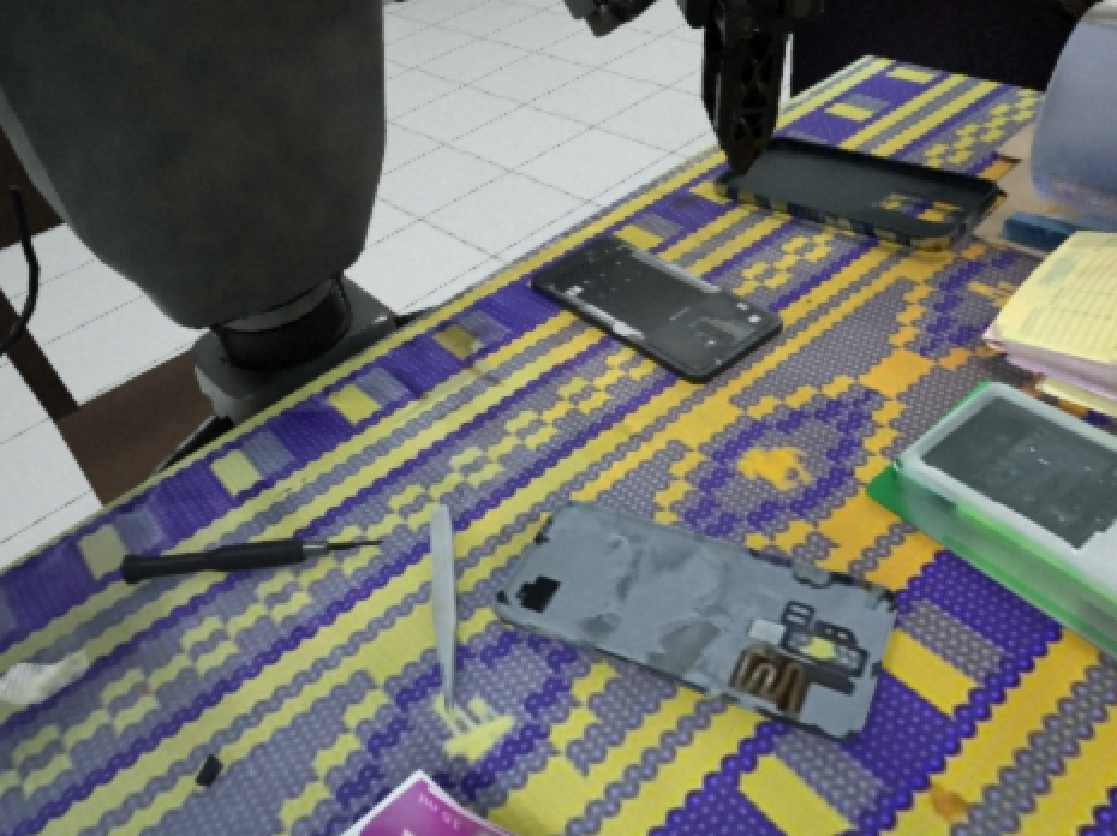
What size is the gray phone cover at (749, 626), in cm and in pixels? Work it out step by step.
True span ≈ 16.1 cm
Opposite edges: (526, 552), (879, 670)
Span in pixels = sqrt((879 - 526)^2 + (670 - 552)^2) = 372 px
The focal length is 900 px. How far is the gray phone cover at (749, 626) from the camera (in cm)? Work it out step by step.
Depth = focal length * true span / span in pixels = 900 * 16.1 / 372 = 39.0 cm
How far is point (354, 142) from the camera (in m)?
0.514
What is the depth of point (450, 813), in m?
0.324
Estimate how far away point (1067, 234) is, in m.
0.527
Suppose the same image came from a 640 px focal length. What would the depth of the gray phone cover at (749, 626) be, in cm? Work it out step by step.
Depth = focal length * true span / span in pixels = 640 * 16.1 / 372 = 27.7 cm
